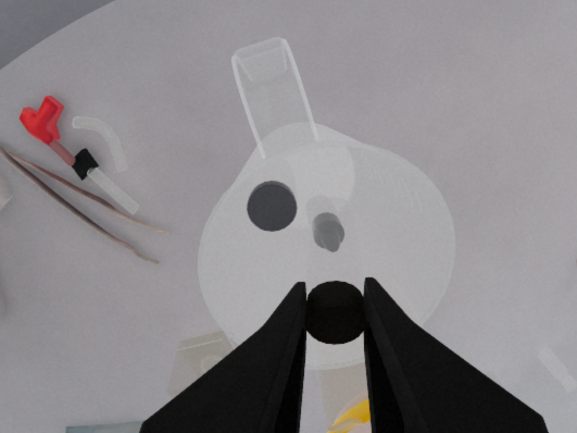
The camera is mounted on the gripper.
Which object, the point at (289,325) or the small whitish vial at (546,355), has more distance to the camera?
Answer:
small whitish vial at (546,355)
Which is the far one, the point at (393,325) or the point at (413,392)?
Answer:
point at (393,325)
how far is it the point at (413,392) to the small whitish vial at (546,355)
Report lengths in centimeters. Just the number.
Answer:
42.5
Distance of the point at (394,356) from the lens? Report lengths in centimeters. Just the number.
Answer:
6.2
